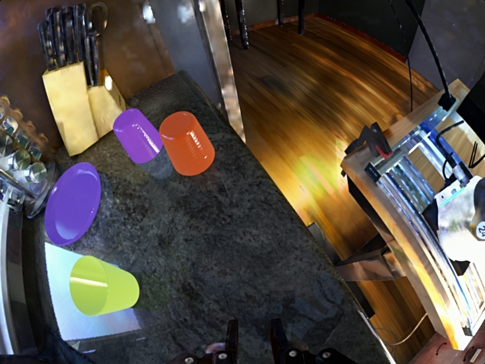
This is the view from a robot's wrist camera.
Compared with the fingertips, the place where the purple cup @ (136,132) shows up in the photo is higher.
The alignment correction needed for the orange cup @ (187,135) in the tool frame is 8 centimeters to the left and 18 centimeters up.
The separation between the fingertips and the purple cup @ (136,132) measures 32 centimeters.
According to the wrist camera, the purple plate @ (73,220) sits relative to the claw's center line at 4 centimeters up.
